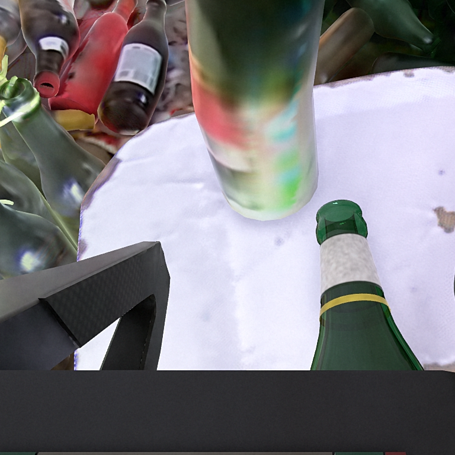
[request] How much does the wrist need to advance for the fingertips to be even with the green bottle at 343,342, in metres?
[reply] The approach depth from the fingertips to the green bottle at 343,342 is about 0.09 m.
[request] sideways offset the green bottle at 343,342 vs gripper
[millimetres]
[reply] Measured sideways from the fingers, the position of the green bottle at 343,342 is 20 mm to the right.
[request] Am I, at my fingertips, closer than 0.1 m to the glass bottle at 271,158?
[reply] Nope.
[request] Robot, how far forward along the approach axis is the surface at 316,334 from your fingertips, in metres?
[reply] The forward distance from the fingertips along the gripper's pointing direction to the surface at 316,334 is 0.14 m.
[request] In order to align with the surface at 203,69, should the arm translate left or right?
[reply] Horizontally, the surface at 203,69 is offset from the gripper to the left.
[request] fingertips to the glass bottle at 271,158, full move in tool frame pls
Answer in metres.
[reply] In the end effector's own frame, reaching the glass bottle at 271,158 takes a move of 0.02 m to the left, 0.04 m down and 0.18 m forward.
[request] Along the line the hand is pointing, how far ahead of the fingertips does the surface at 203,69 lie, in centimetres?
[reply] The remaining forward travel before the fingers are even with the surface at 203,69 is 16 cm.
